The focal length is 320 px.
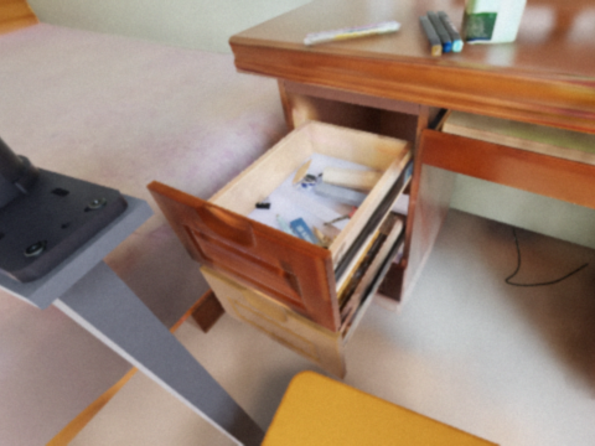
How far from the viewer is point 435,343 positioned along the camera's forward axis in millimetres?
871

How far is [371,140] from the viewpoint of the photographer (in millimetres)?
625

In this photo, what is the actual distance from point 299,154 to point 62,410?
0.692 metres

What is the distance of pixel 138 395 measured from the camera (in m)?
0.936

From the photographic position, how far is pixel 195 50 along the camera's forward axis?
1.477 meters

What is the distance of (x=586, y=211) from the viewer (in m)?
0.925

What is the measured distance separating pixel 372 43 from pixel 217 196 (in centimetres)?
33.6

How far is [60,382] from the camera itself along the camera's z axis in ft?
2.194

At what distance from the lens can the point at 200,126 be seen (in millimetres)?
946

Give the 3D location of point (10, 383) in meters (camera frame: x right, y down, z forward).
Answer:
(-0.473, 0.269, 0.604)

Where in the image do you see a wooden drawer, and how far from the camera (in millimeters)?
(285, 283), 428 millimeters

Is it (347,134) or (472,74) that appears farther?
(347,134)

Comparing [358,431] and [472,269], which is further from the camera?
[472,269]

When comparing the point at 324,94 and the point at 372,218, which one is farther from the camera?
the point at 324,94

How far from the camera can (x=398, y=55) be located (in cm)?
41.1

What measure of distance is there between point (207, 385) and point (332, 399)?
0.623 ft

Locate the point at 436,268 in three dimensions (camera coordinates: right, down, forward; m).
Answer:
(0.480, 0.155, 1.045)

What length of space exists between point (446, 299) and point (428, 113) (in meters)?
0.677
